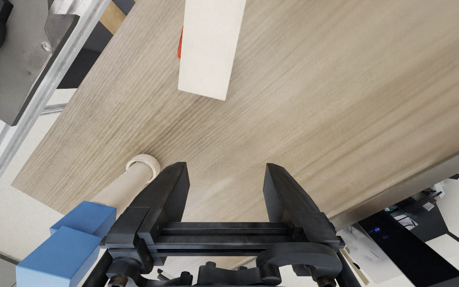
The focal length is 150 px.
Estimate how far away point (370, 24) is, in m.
0.157
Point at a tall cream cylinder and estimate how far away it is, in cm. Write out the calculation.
Pixel: (140, 172)
Edges: (114, 179), (134, 196)
Size in the image = sqrt((134 - 114)**2 + (196 - 179)**2) = 26 px
Actual size ~ 3.0 cm
Depth = focal length * actual size / size in the image = 150 * 3.0 / 26 = 17.3 cm
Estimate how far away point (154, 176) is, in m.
0.214
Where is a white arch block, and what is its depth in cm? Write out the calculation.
Pixel: (218, 45)
Edges: (182, 39), (235, 50)
Size in the image = sqrt((235 - 182)**2 + (50 - 39)**2) = 54 px
Actual size ~ 2.9 cm
Depth = focal length * actual size / size in the image = 150 * 2.9 / 54 = 8.1 cm
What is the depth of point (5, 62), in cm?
16.9
